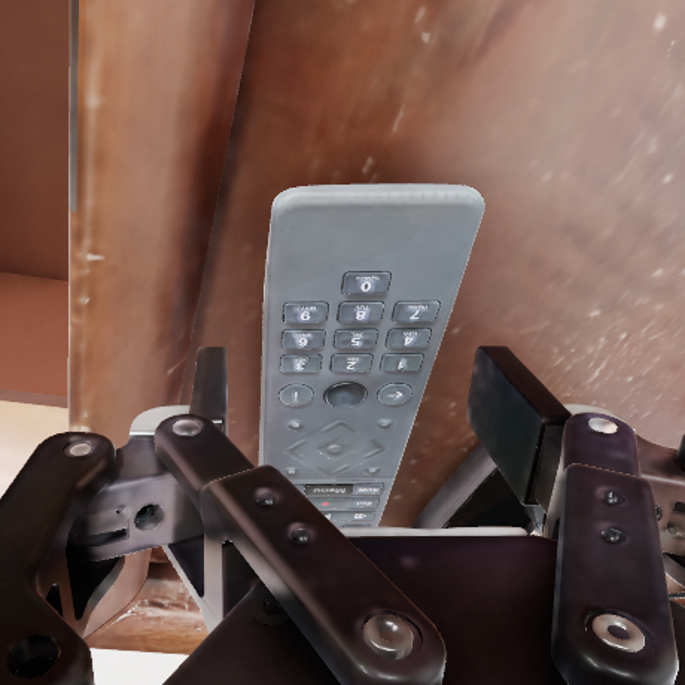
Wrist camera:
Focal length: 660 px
point (468, 297) vs point (66, 146), which is further away -> Of point (468, 297) and point (66, 146), the one with the larger depth is point (66, 146).
Find which of point (545, 414) and point (20, 122) lies farther from the camera. -> Between point (545, 414) and point (20, 122), the one lying at greater depth is point (20, 122).
Need to know the nearer one: point (273, 651) or point (393, 456). -> Of point (273, 651) and point (393, 456), the shallower in depth is point (273, 651).
